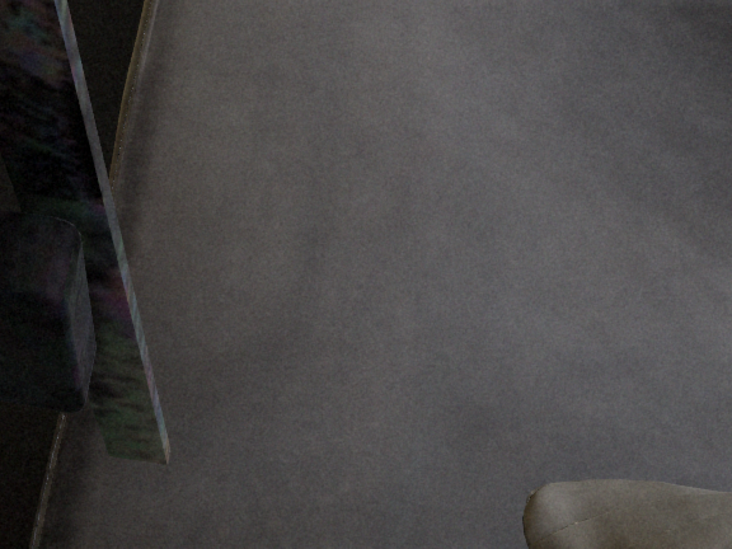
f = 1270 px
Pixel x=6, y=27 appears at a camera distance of 0.167 m.
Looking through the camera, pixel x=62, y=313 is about 0.192 m away.
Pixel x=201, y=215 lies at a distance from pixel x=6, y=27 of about 0.355 m.
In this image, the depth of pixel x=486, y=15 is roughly 0.554 m.
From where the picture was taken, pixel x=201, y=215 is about 0.522 m away.
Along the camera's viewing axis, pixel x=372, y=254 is 0.498 m out.
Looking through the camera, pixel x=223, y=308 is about 0.496 m away.
